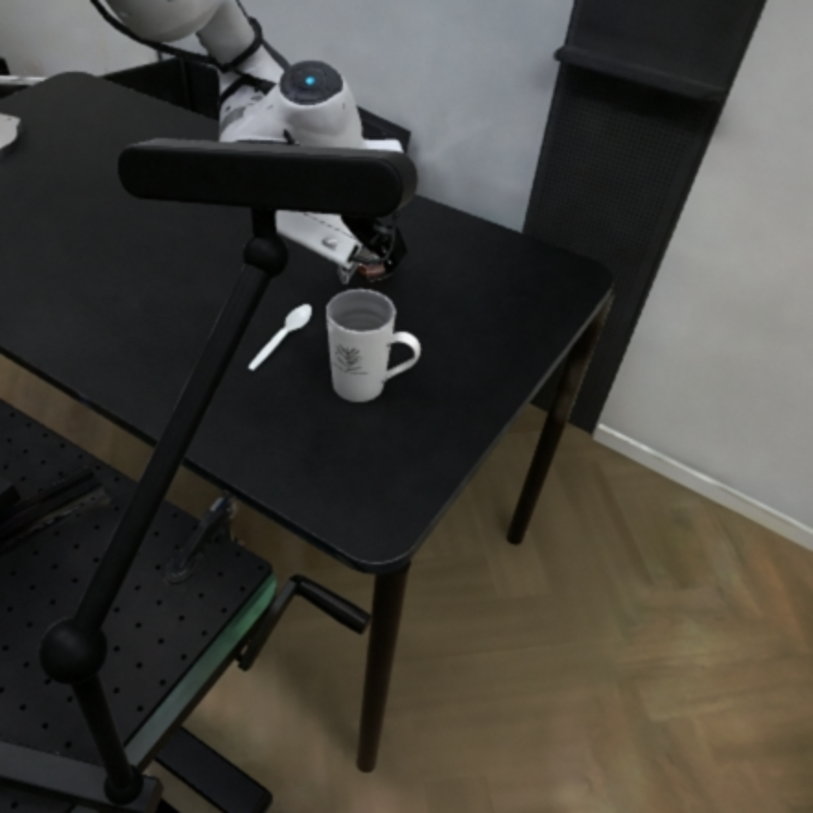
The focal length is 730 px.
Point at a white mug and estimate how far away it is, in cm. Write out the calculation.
Location: (369, 354)
Opposite edges: (369, 289), (378, 394)
Size in the image = sqrt((378 - 369)**2 + (394 - 289)**2) = 105 px
Actual size ~ 13.8 cm
Depth = focal length * actual size / size in the image = 730 * 13.8 / 105 = 95.9 cm
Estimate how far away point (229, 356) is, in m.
0.434
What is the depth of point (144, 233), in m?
1.230
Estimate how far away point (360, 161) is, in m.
0.375
